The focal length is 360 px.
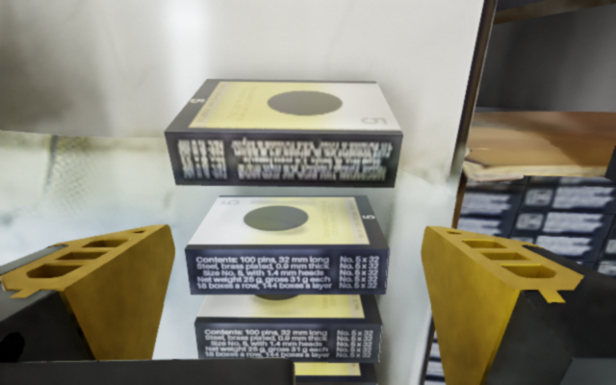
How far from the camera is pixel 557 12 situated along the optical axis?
0.274m

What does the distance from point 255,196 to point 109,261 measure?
0.075 meters

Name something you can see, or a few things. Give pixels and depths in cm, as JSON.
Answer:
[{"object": "small box", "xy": [239, 122], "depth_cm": 10.6}]

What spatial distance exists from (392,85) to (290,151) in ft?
0.222

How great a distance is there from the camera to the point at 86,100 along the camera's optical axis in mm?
150

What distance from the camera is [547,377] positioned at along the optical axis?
0.068 meters

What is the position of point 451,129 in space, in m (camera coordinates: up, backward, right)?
(0.027, -0.154, 0.061)

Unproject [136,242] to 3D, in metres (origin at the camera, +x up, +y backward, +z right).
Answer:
(-0.015, -0.110, -0.052)

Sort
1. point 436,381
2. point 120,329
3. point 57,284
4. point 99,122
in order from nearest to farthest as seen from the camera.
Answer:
point 57,284 < point 120,329 < point 99,122 < point 436,381

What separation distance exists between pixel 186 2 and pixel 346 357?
14.5 cm

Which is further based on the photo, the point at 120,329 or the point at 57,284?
the point at 120,329

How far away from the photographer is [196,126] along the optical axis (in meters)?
0.103

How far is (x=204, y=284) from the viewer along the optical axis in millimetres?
121

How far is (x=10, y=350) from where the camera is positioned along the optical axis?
67 mm

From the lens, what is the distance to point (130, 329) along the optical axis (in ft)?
0.341

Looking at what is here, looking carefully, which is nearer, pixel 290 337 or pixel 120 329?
pixel 120 329

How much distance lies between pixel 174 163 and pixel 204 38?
6.3 cm

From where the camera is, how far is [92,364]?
5.5cm
